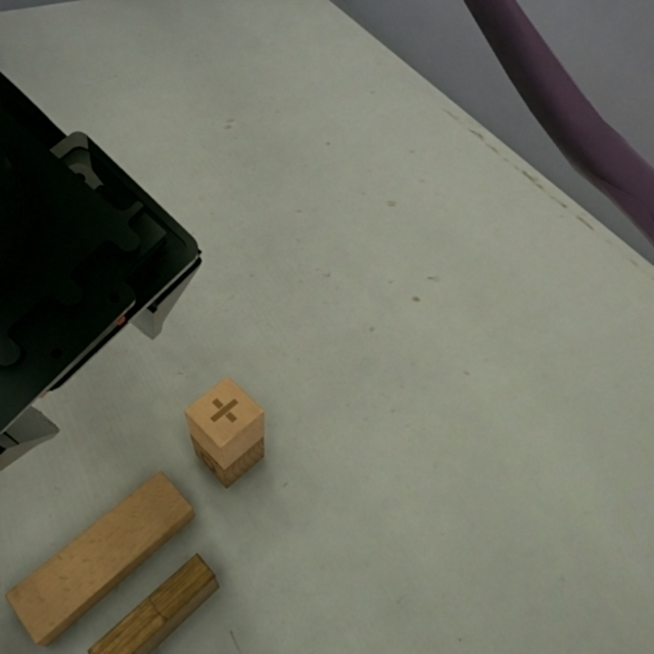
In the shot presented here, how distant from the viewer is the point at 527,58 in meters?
0.083

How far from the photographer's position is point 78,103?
520 mm

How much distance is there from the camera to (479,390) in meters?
0.366

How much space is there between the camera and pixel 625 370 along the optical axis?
0.388m

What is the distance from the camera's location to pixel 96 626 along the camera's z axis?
10.40 inches

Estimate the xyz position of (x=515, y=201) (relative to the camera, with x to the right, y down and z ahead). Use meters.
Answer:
(0.176, -0.117, 0.492)

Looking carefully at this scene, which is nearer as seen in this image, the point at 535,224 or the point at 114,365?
the point at 114,365

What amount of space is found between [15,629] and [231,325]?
210 mm

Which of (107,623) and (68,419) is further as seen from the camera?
(68,419)

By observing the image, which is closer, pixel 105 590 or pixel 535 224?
pixel 105 590

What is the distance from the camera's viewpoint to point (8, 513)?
0.292m

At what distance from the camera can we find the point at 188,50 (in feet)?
1.962

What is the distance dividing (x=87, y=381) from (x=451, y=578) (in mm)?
253

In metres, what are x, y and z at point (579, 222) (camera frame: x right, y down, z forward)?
(0.232, -0.096, 0.483)

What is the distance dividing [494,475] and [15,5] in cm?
77.5

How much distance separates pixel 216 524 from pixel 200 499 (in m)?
0.018

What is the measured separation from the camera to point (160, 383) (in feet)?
1.139
